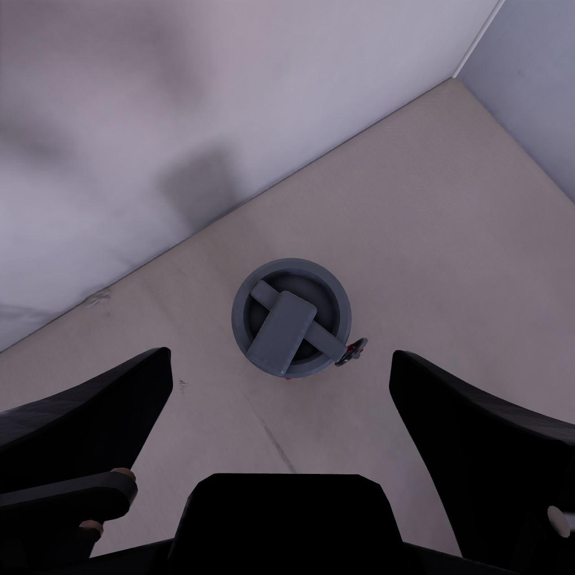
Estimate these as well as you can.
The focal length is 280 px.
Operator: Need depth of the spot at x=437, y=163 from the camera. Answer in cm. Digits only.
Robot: 36.1
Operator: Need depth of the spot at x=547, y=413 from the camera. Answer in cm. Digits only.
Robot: 30.2
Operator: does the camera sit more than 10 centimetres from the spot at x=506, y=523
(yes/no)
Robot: No
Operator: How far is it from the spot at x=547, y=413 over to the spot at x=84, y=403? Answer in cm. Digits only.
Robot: 41.7
